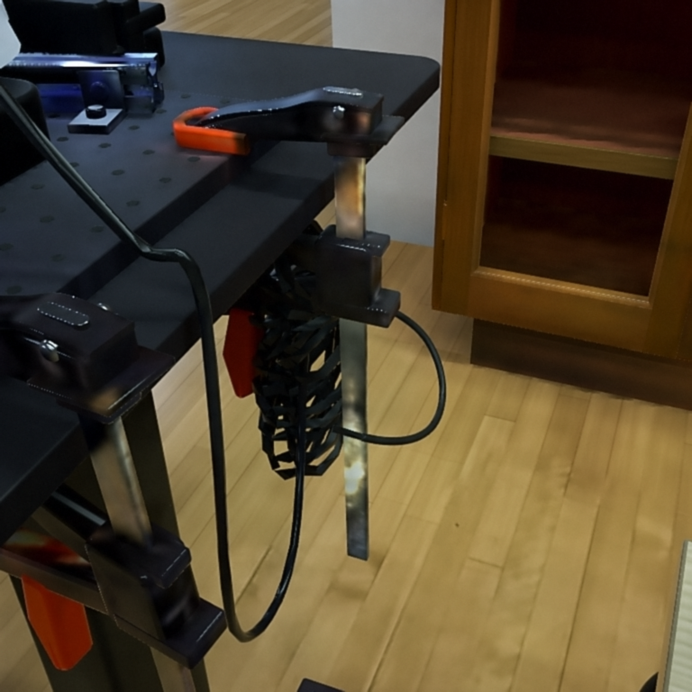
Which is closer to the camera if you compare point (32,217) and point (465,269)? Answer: point (32,217)
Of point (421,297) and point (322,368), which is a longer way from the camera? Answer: point (421,297)
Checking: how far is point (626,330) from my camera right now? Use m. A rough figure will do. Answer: 1.5
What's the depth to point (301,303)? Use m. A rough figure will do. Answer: 0.4
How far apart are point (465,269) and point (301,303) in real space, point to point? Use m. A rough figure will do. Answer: 1.1
